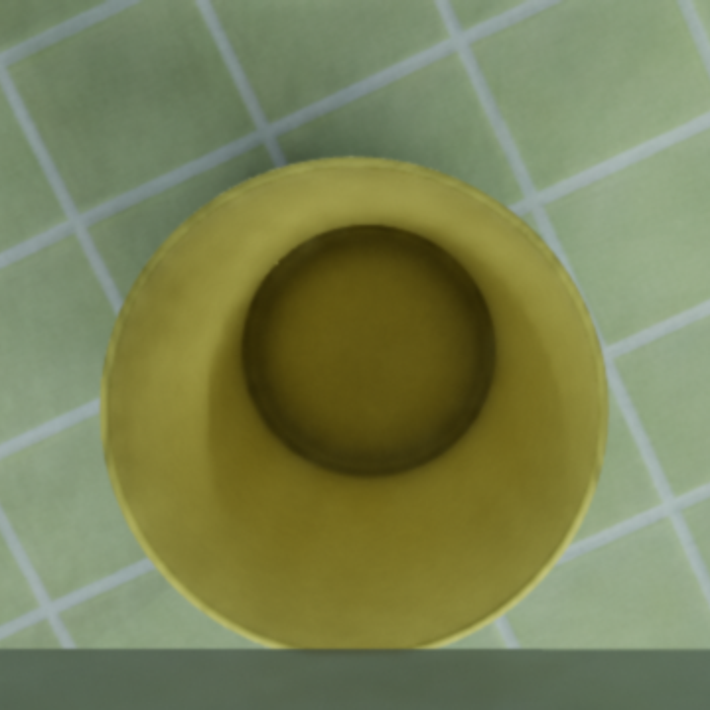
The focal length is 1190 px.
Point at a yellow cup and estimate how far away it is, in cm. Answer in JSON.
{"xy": [371, 330], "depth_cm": 25.4}
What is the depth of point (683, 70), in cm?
26.9
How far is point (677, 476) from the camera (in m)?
0.282
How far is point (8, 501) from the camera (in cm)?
28.2
